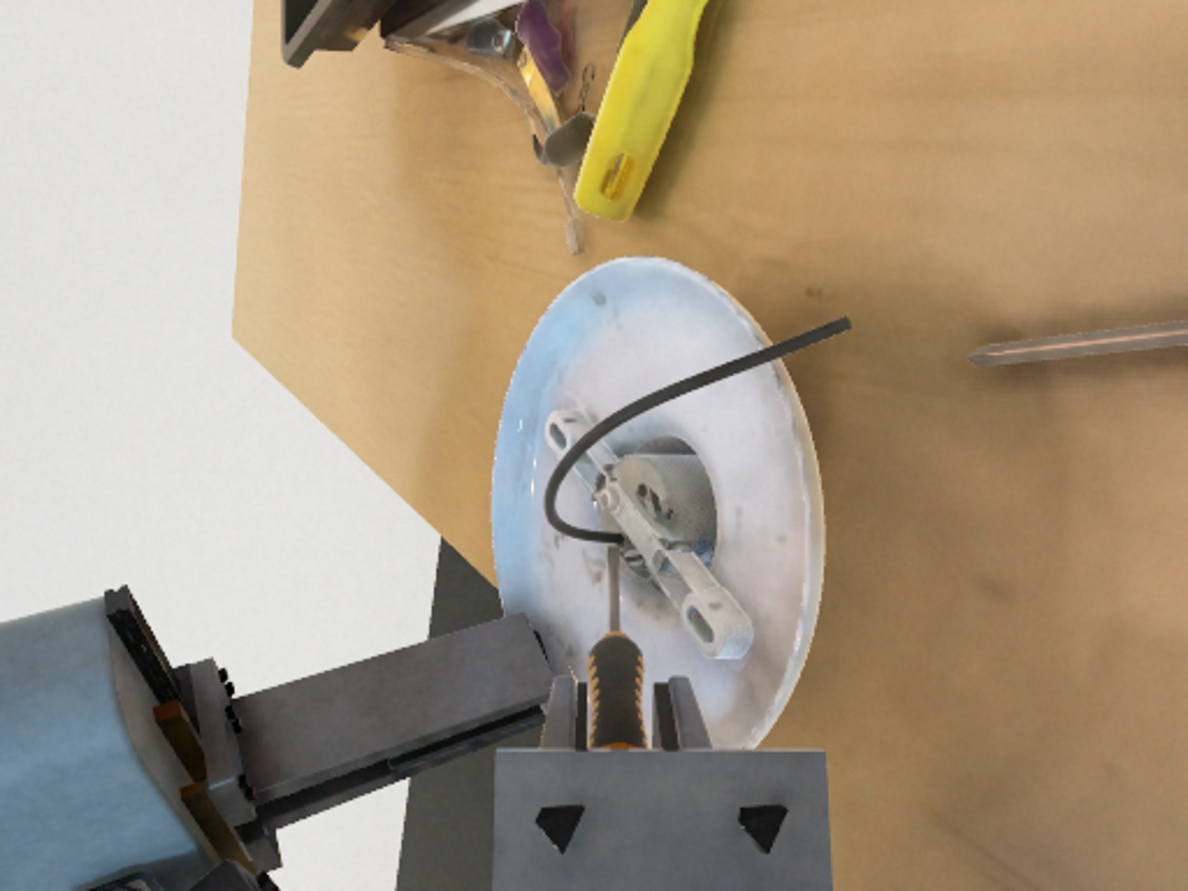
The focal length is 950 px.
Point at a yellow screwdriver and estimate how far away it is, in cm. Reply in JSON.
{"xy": [648, 93], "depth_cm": 30.4}
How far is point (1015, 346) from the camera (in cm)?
20.2
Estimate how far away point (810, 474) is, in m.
0.202
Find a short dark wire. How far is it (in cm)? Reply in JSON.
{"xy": [817, 335], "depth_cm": 20.0}
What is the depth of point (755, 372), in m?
0.228
